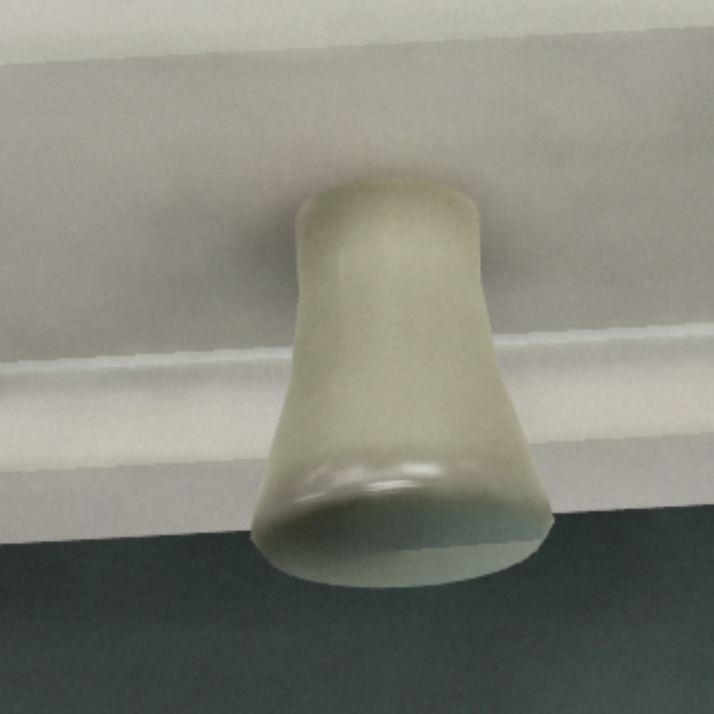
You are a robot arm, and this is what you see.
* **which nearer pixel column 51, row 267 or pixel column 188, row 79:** Pixel column 188, row 79.
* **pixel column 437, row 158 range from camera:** 12.9 centimeters.
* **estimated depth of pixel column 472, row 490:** 12.1 centimeters.
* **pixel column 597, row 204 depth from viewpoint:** 13.6 centimeters.
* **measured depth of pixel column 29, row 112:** 12.2 centimeters.
